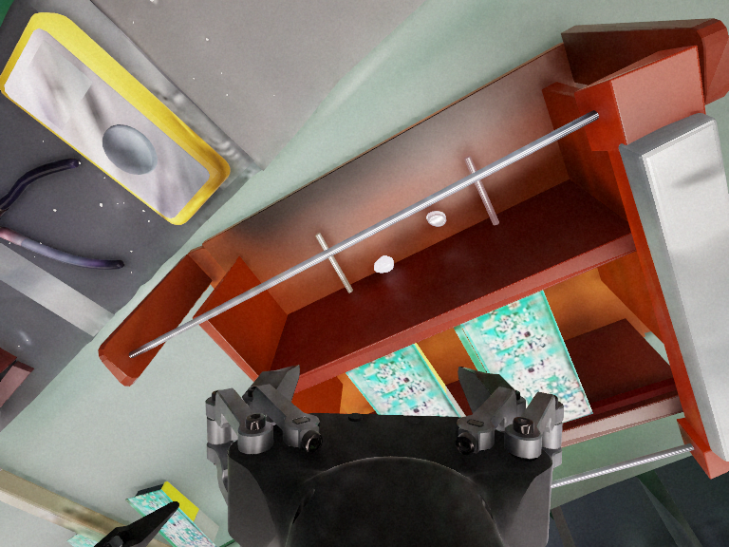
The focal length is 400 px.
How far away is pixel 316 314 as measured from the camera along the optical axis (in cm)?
42.5

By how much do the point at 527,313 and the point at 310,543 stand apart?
0.932 ft

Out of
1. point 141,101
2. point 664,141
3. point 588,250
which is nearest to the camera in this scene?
point 664,141

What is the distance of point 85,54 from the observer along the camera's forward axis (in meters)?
0.312

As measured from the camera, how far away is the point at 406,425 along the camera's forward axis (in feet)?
0.434

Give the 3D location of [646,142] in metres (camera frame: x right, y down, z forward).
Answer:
(0.139, -0.064, 0.199)

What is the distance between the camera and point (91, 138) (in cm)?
34.1

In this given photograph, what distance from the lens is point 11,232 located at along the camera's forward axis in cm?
42.1

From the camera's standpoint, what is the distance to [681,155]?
0.642 ft

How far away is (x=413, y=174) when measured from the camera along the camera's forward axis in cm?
38.1

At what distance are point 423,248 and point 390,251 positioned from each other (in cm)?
3.5

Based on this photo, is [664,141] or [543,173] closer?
[664,141]

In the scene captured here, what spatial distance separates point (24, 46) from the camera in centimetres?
30.6

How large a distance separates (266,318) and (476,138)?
0.270 metres

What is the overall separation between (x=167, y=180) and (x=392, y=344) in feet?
0.805

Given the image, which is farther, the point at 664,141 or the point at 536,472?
the point at 664,141

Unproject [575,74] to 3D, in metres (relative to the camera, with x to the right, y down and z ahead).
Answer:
(0.169, -0.159, 0.322)

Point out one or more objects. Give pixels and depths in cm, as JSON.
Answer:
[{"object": "yellow-edged rectangular block", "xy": [38, 83], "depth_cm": 31.8}, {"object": "dark red block", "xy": [7, 382], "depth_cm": 53.2}]
